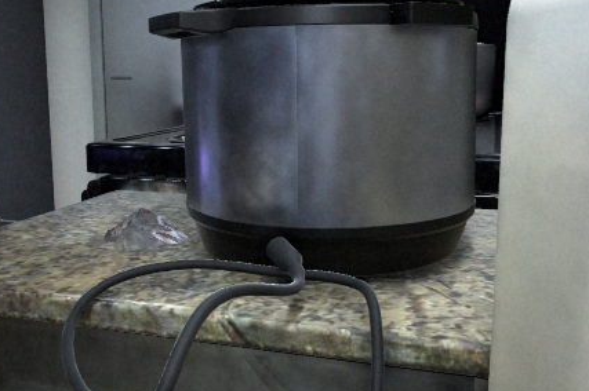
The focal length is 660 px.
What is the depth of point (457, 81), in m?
0.47
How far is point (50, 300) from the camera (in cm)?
44.6
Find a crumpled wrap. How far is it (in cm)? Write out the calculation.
Location: (153, 226)
Opposite edges: (104, 235), (173, 223)
Apparent span = sqrt((173 - 104)^2 + (235 - 223)^2) = 70 px
Real span ≈ 6.2 cm
Depth = focal length * real span / apparent span = 660 * 6.2 / 70 = 58.5 cm
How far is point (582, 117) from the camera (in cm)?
19.0
